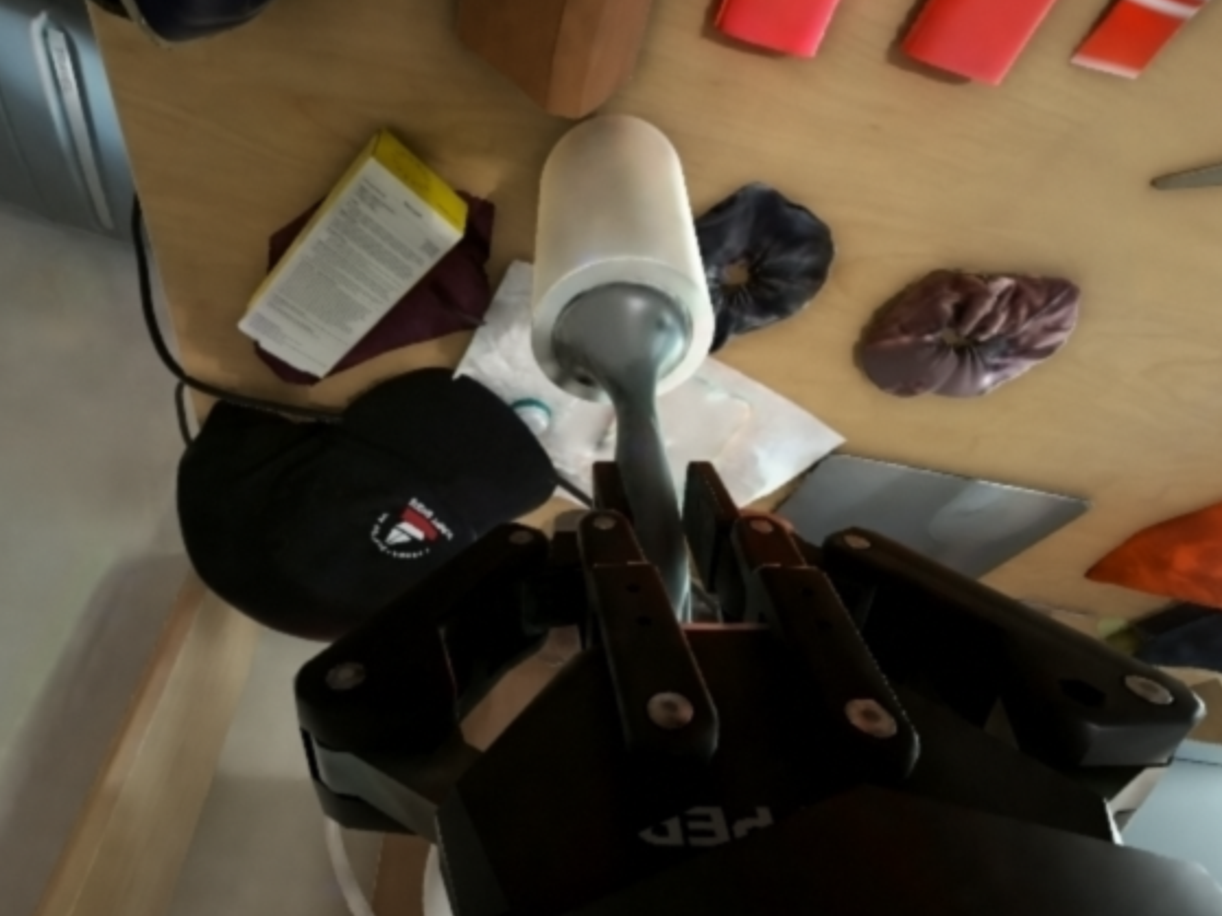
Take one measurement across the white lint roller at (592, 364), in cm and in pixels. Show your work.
True size ≈ 6.0 cm
Opposite edges: (536, 361), (694, 371)
Apparent size = √((694 − 536)² + (371 − 361)²) = 158 px
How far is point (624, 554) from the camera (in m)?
0.12
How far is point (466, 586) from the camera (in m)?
0.11
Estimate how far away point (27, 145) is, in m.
0.79
